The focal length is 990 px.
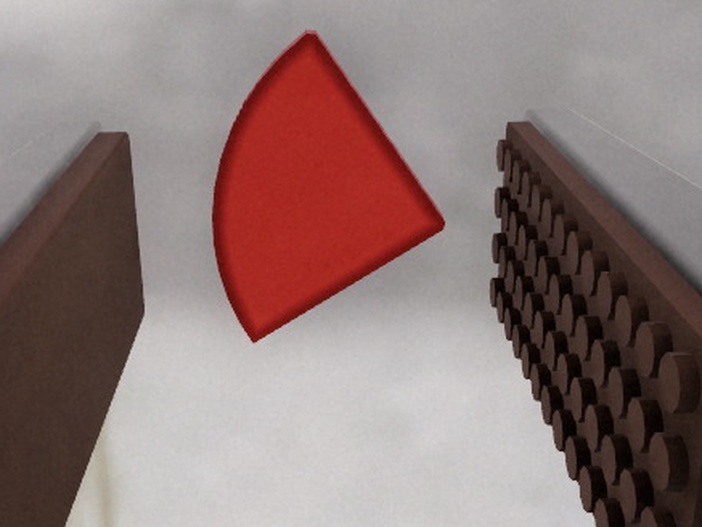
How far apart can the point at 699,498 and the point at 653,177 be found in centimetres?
3.0

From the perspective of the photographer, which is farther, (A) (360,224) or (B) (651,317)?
(A) (360,224)

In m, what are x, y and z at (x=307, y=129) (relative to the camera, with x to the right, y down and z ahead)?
(-0.005, -0.014, 0.104)

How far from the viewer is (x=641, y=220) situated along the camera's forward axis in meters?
0.067

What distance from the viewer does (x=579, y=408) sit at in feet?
0.231

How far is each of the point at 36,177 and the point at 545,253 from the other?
0.138 ft

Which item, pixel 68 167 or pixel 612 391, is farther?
pixel 68 167

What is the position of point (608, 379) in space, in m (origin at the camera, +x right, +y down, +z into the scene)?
(0.016, 0.007, 0.064)

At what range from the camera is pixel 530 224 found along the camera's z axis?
89mm

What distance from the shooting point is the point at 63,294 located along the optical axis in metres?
0.070

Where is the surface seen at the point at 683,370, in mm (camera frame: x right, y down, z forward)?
(17, 5, 52)

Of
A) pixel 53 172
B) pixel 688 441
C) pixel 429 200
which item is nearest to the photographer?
pixel 688 441

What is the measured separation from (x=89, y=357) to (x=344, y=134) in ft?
0.131

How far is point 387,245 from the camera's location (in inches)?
4.30

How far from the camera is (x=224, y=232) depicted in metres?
0.108

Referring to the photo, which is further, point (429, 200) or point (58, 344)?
point (429, 200)

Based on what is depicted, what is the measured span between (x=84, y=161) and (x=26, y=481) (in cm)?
3.5

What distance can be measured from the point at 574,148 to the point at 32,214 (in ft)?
0.146

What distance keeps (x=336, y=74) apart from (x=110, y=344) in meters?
0.037

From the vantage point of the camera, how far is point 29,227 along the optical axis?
0.225ft

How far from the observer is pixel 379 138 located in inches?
4.13

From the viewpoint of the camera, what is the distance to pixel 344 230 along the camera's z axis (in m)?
0.108

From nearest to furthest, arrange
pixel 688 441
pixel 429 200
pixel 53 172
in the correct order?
pixel 688 441, pixel 53 172, pixel 429 200
